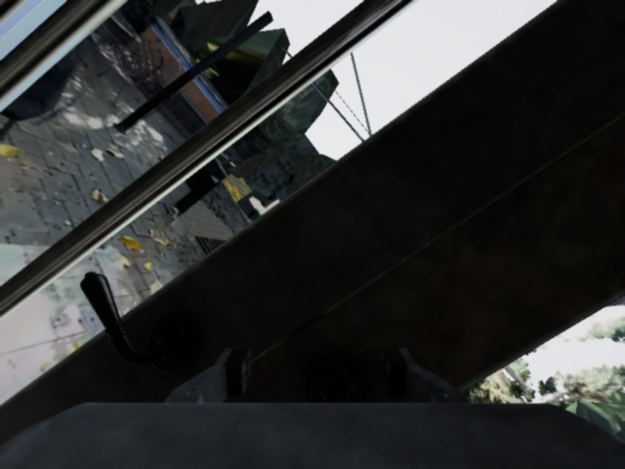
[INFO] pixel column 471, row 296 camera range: 22.9 cm
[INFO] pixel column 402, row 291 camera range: 24.1 cm
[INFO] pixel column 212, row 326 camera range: 27.4 cm
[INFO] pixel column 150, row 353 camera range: 24.1 cm
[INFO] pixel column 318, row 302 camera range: 25.5 cm
